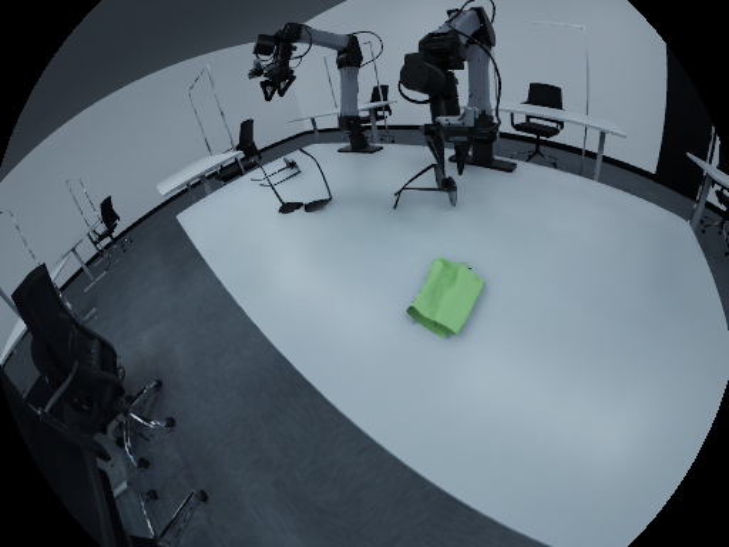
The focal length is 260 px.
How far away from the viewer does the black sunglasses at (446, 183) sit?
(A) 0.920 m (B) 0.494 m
(B) 0.494 m
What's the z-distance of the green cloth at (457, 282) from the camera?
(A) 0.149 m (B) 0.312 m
(B) 0.312 m
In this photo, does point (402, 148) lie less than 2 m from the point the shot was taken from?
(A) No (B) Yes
(B) Yes
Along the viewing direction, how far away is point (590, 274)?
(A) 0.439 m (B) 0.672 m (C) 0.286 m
(C) 0.286 m
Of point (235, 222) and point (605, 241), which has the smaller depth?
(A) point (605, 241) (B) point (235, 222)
(A) point (605, 241)
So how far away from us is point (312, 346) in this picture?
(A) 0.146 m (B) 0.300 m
(B) 0.300 m
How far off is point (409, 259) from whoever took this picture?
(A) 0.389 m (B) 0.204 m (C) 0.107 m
(A) 0.389 m
